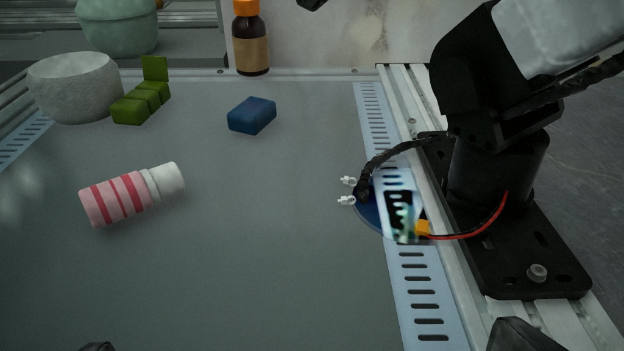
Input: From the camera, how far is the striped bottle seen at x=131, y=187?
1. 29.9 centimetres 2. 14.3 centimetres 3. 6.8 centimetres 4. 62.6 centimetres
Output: 1.
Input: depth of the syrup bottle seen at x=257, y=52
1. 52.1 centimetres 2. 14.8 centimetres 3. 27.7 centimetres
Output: 1.
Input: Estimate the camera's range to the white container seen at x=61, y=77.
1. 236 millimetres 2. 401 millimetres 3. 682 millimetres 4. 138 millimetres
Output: 2.
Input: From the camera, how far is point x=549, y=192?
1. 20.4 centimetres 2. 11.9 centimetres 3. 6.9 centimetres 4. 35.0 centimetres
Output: 4.
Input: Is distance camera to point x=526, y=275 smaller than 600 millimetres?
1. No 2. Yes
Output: 2.
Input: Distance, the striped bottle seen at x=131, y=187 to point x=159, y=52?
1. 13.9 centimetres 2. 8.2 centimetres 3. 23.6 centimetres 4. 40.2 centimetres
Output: 4.
